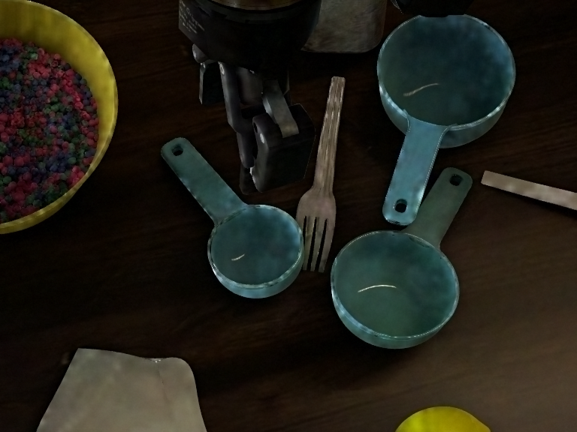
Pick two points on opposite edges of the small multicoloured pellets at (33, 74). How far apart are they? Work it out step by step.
Actual size ≈ 3.0 cm
Endpoints: (30, 89), (41, 48)
Apparent size = sqrt((41 - 30)^2 + (89 - 48)^2) = 42 px
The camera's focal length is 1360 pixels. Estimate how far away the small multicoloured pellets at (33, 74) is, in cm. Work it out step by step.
Distance from the camera = focal length * actual size / apparent size = 1360 * 3.0 / 42 = 97.1 cm
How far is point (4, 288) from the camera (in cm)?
89.5
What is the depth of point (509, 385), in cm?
86.2
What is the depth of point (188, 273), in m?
0.899
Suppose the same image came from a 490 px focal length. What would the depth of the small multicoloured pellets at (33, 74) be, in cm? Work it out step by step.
Distance from the camera = focal length * actual size / apparent size = 490 * 3.0 / 42 = 35.0 cm
